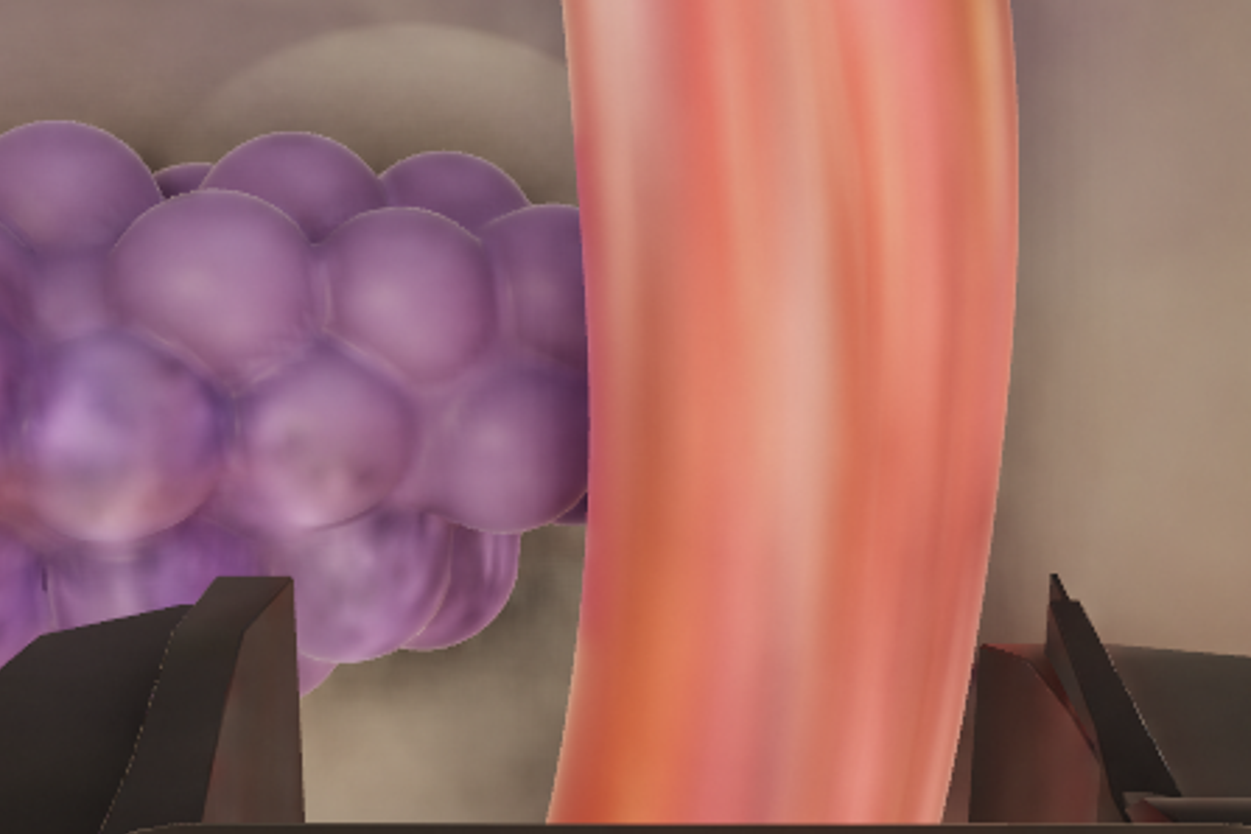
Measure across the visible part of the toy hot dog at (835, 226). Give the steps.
True size ≈ 2.6 cm
Opposite edges: (579, 226), (1018, 226)
Size in the image = 1018 − 579 = 439 px
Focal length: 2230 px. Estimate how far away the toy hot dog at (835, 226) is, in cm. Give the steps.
Distance = focal length × true size ÷ size in the image = 2230 × 2.6 ÷ 439 = 13.2 cm
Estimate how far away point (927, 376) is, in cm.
12.8
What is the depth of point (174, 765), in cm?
8.9
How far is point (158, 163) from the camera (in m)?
0.176
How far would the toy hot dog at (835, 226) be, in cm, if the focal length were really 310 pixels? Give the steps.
Distance = focal length × true size ÷ size in the image = 310 × 2.6 ÷ 439 = 1.8 cm
